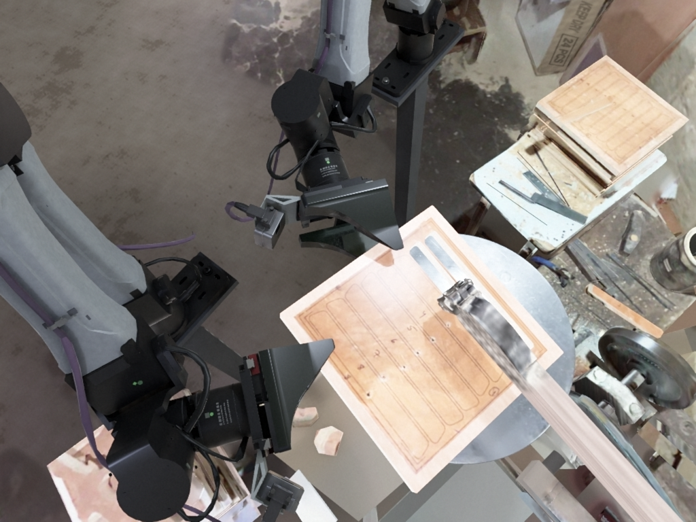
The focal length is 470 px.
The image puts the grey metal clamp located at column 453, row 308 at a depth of 49.1 cm.
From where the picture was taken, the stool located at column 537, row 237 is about 110.5 cm away.
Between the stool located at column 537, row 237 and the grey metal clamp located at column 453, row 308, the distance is 70.6 cm.
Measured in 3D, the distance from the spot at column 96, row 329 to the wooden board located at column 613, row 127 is 108.0 cm.
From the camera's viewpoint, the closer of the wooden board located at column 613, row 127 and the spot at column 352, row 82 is the spot at column 352, row 82.
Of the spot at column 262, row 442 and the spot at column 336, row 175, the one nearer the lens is the spot at column 262, row 442.
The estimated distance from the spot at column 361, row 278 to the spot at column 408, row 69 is 46.3 cm.
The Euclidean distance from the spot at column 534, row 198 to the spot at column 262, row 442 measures 92.5 cm.
